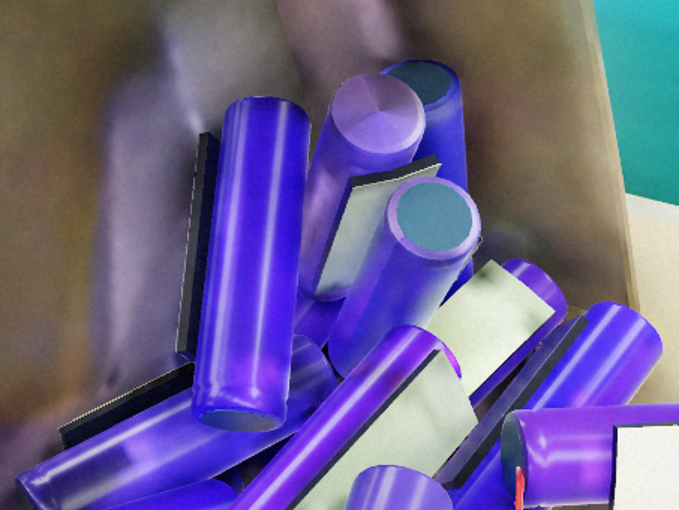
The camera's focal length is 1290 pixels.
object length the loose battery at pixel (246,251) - 69 millimetres
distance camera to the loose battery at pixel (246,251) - 254 millimetres
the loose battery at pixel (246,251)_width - 23 millimetres
